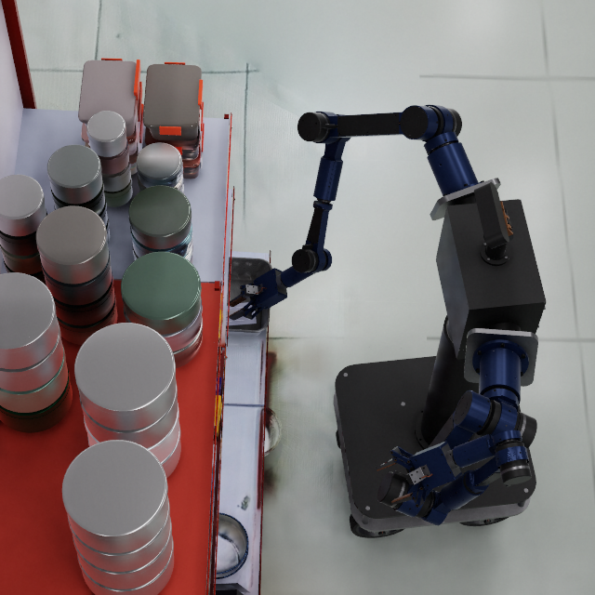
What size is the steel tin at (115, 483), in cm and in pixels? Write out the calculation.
True size ≈ 21.5 cm
Opposite edges: (115, 439), (115, 553)
Size in the image = 553 - 439 = 114 px
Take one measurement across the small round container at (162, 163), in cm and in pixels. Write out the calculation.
True size ≈ 10.4 cm
Opposite edges: (136, 165), (182, 163)
Size in the image = √((182 - 136)² + (165 - 163)²) = 46 px
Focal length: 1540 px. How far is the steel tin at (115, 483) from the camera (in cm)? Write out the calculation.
Depth = focal length × true size / size in the image = 1540 × 21.5 / 114 = 290.4 cm
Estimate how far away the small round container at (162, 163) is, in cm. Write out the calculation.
Depth = focal length × true size / size in the image = 1540 × 10.4 / 46 = 348.2 cm
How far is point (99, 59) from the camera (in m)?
5.557
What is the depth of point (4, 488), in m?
3.335
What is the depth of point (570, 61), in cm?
561.9
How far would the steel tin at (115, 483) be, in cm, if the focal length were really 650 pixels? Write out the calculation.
Depth = focal length × true size / size in the image = 650 × 21.5 / 114 = 122.6 cm
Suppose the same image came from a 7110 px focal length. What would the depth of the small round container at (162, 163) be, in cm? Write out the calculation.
Depth = focal length × true size / size in the image = 7110 × 10.4 / 46 = 1607.5 cm
